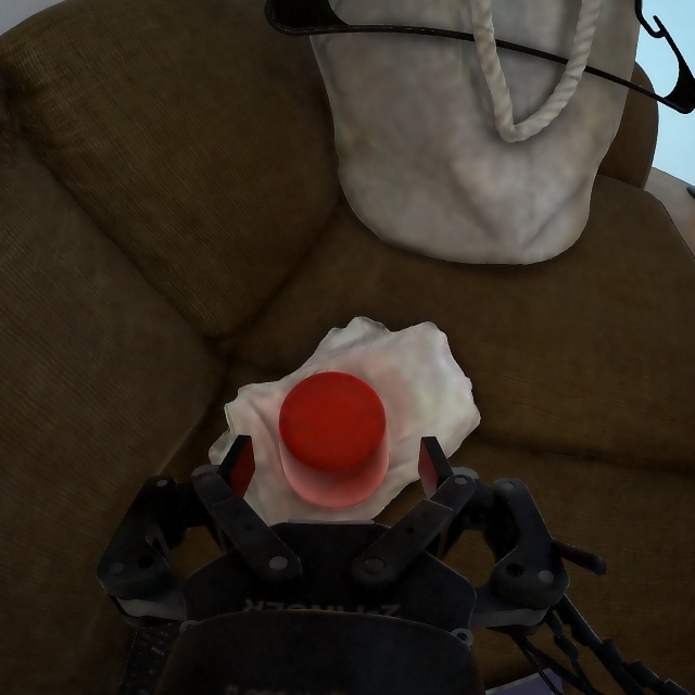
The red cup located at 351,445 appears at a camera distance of 165 mm.
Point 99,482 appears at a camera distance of 172 mm.
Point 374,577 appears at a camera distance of 77 mm.
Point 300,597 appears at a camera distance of 75 mm.
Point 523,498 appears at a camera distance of 108 mm.
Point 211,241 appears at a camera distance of 296 mm.
